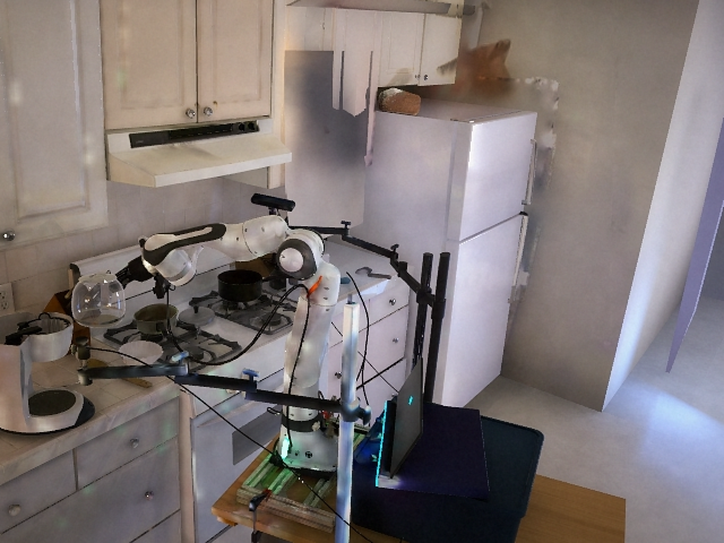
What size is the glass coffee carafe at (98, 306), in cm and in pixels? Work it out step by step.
Physical span ≈ 16.2 cm
Edges: (98, 272), (98, 327)
Span in pixels = 327 − 272 = 55 px
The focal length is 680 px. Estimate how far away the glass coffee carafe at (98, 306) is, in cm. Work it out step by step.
Depth = focal length × physical span / span in pixels = 680 × 16.2 / 55 = 200.3 cm
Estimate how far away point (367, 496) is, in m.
1.896
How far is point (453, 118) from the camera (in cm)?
313.7
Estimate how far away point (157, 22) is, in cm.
218.4
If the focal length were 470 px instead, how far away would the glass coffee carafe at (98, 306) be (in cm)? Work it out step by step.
Depth = focal length × physical span / span in pixels = 470 × 16.2 / 55 = 138.4 cm
